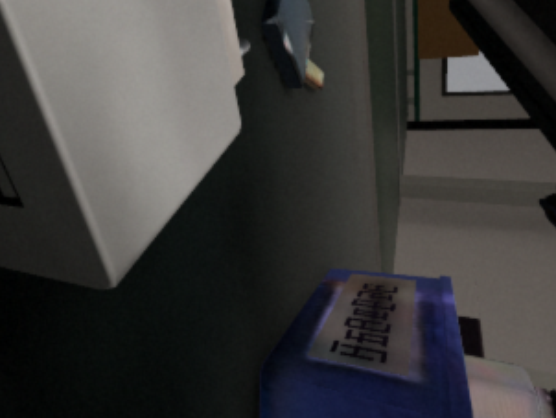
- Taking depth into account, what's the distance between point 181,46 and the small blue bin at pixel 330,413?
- 0.145 meters
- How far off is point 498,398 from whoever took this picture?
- 0.489 meters
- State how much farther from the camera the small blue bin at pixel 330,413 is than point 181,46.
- 0.109 meters
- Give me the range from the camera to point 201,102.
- 0.064 meters
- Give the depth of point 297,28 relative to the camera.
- 0.169 meters
